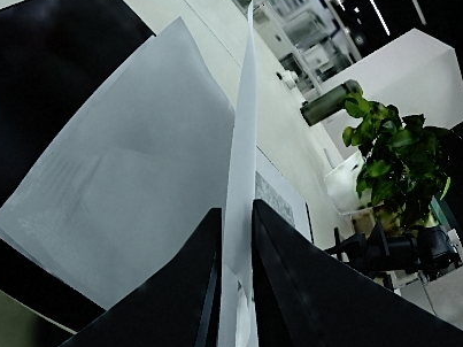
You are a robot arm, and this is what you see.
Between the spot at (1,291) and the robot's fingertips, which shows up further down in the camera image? the spot at (1,291)
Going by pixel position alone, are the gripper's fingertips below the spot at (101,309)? no
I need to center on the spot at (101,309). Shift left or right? left
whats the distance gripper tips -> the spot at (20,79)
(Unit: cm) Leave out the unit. 16.1
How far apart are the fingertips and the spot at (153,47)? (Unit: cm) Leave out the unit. 20.4
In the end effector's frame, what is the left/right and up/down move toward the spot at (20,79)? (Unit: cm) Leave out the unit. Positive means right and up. (-13.5, 3.2)
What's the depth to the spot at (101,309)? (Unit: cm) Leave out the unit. 12.2
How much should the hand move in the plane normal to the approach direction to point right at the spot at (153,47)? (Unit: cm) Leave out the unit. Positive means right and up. (-6.9, 3.2)
